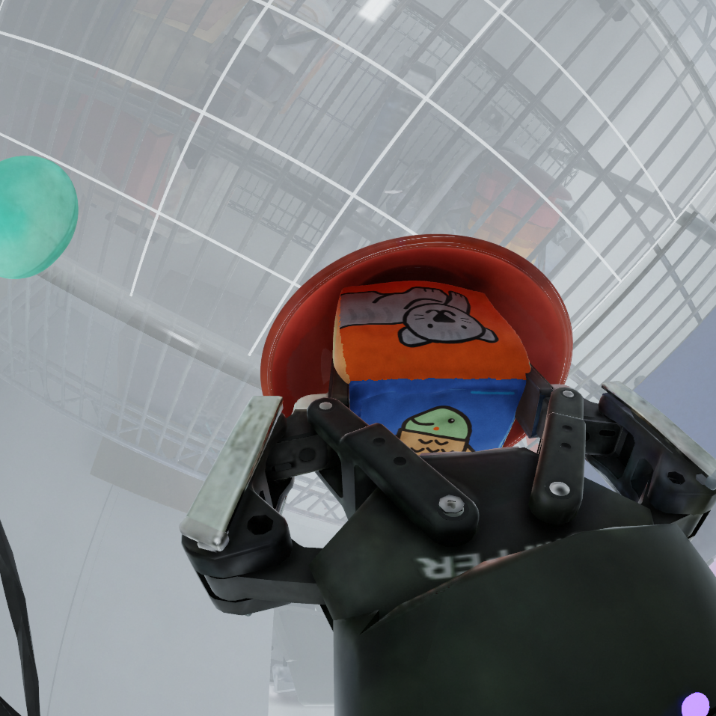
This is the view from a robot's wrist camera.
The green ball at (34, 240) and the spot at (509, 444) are 282 mm apart.
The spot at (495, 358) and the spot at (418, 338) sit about 31 mm from each other.
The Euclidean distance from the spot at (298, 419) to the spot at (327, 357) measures 106 mm.
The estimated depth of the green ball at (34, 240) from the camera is 132 mm.
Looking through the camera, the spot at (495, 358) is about 144 mm away.
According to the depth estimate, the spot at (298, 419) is 124 mm from the camera.
